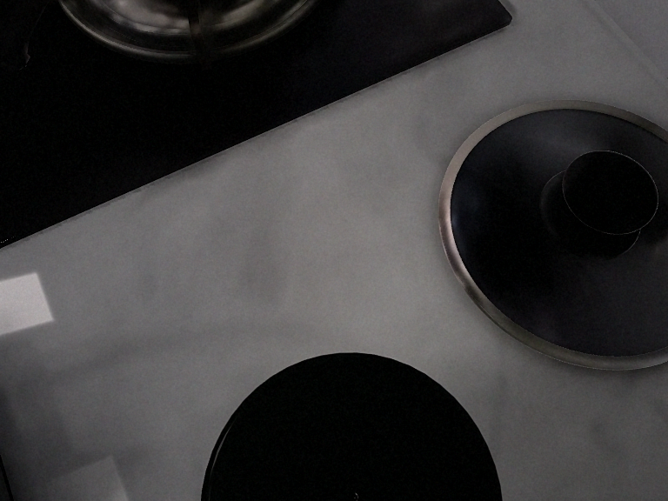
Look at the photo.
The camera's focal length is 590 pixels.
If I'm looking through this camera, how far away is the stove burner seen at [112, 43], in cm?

44.0 cm

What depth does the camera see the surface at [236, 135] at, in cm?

41.8 cm

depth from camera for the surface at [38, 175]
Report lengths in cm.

40.5 cm

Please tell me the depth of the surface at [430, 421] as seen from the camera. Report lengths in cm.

6.2 cm

